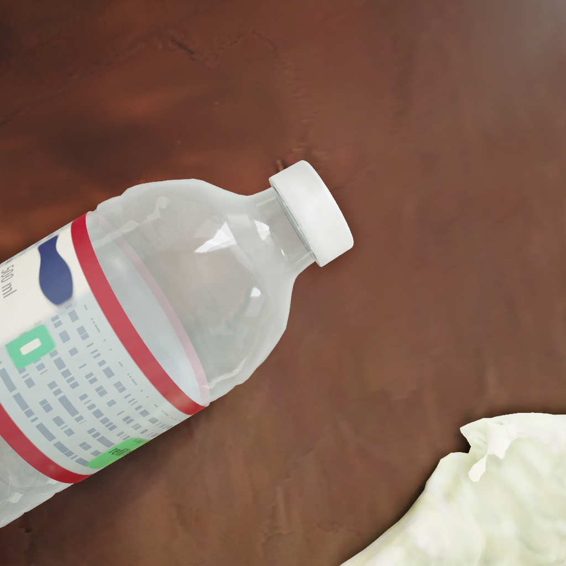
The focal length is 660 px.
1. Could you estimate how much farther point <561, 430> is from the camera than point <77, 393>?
35 millimeters
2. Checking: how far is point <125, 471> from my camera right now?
216 millimeters
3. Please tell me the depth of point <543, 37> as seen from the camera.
218 millimeters
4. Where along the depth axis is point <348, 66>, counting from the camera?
222 millimeters
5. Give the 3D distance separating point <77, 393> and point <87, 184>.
91 millimeters
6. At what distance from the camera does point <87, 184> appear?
225 millimeters
